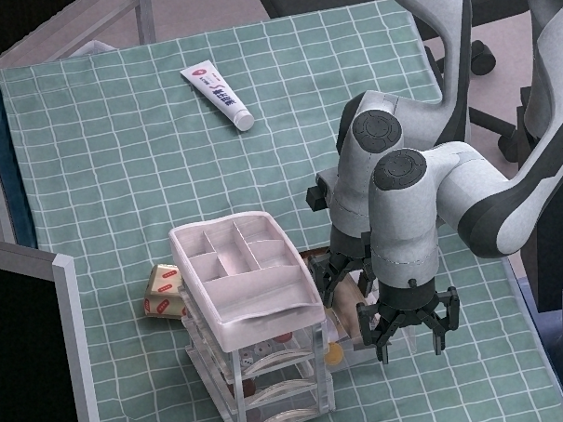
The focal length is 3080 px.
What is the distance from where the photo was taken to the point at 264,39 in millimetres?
5114

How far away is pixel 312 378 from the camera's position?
4.431m

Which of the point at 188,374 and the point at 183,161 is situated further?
the point at 183,161

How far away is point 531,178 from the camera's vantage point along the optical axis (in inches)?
154.48

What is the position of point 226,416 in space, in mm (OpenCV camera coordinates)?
(-80, 299, 4474)

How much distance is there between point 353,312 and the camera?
4.457 m

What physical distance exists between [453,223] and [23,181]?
3.654 feet

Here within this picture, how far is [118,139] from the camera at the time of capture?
16.249ft

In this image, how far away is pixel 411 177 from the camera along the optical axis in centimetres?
391.8

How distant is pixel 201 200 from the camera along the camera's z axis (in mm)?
4833

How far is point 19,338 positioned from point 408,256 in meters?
0.765

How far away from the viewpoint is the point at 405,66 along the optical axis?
16.522ft

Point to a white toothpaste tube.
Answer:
(198, 73)

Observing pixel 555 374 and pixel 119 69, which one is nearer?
pixel 555 374

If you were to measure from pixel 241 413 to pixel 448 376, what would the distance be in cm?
32.3

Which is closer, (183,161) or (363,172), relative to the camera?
(363,172)

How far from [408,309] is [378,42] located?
3.635 feet

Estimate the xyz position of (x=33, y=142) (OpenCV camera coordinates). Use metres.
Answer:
(-0.399, -0.110, 4.956)
